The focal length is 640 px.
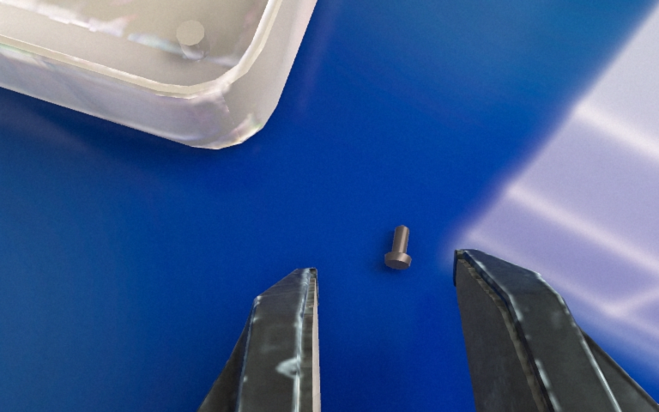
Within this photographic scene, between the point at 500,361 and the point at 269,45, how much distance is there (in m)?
0.067

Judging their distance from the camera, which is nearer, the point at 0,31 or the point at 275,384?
the point at 275,384

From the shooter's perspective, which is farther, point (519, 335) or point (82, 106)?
point (82, 106)

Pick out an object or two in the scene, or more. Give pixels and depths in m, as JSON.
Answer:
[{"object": "small screw", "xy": [404, 260], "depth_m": 0.121}]

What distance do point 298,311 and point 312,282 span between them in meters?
0.019

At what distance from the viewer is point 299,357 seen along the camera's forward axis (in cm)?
7.0

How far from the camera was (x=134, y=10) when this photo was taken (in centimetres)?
14.0

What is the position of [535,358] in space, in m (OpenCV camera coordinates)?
(0.022, 0.016, 0.067)

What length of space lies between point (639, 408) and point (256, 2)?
0.358 ft

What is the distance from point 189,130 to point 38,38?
0.150 feet

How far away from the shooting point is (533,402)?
0.209 ft

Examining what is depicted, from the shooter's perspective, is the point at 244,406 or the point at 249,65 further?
the point at 249,65

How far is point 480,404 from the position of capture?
0.291 feet

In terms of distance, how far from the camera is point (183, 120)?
11.7 centimetres

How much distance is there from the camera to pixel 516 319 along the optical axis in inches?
2.85

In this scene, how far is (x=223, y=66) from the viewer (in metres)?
0.136

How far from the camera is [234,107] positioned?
0.116 meters

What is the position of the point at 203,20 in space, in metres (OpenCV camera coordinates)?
(-0.027, -0.040, 0.139)
